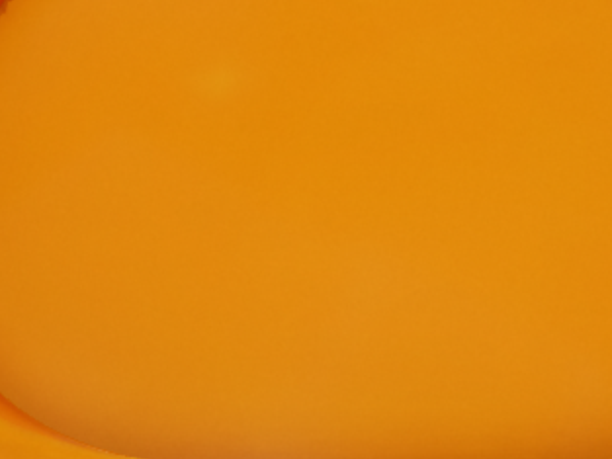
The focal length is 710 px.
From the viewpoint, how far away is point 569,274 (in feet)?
0.162

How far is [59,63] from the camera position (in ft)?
0.235

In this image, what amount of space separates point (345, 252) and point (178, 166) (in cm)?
1.8

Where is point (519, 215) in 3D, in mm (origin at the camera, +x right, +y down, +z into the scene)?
(16, -1, 53)

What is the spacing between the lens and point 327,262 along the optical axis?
5.4 cm

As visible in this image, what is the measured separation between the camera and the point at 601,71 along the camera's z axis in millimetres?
61

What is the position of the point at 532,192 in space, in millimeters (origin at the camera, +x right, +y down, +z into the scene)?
(18, -3, 54)

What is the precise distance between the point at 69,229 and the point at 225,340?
0.018 m

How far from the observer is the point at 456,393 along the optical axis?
4.6 cm

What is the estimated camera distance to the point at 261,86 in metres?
0.066

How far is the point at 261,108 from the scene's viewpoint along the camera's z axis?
0.064m

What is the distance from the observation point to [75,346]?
0.177 feet

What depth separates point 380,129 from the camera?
0.061m

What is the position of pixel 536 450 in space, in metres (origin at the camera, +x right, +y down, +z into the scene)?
(0.015, 0.015, 0.043)

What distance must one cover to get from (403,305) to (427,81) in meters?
0.023

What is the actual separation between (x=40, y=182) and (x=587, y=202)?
0.048m

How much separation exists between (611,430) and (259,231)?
3.1cm
